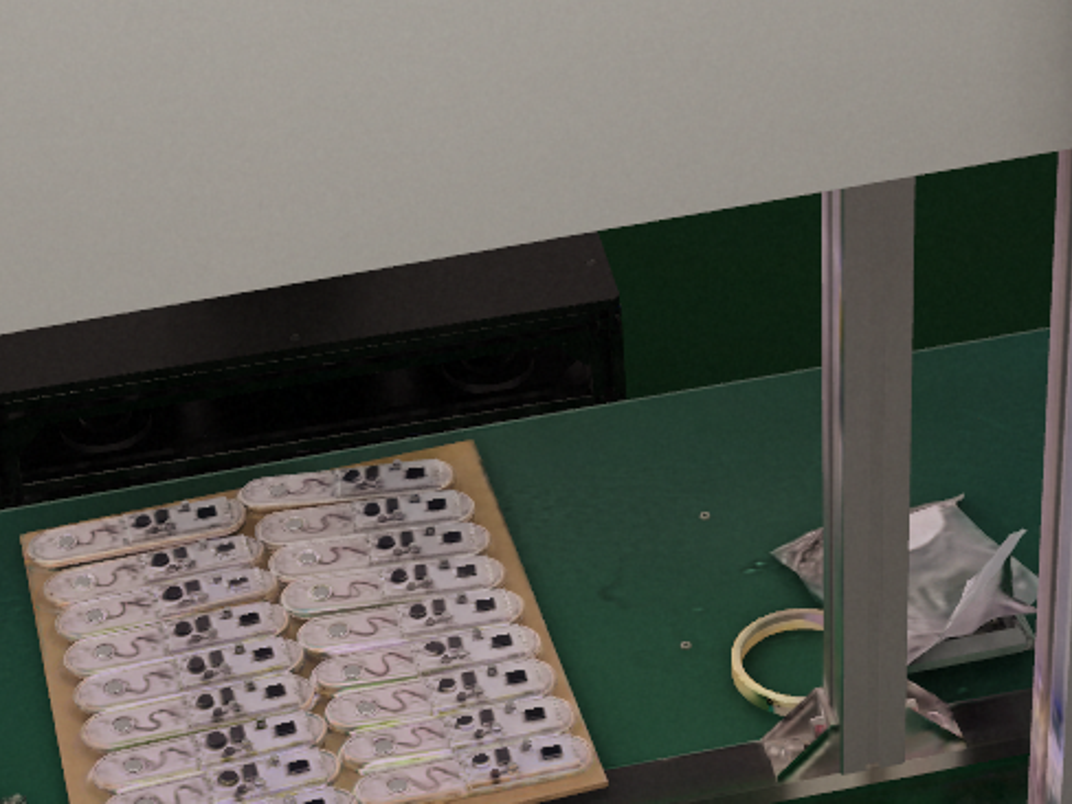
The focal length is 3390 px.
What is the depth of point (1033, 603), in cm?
213.1
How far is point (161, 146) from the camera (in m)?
1.266
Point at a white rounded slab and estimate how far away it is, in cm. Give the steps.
Location: (418, 778)
Edges: (355, 797), (592, 749)
Span in pixels = √((592 - 355)² + (797 - 749)²) = 242 px
True span ≈ 14.5 cm
Depth = focal length · true span / span in pixels = 3390 · 14.5 / 242 = 203.1 cm
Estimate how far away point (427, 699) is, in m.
2.079
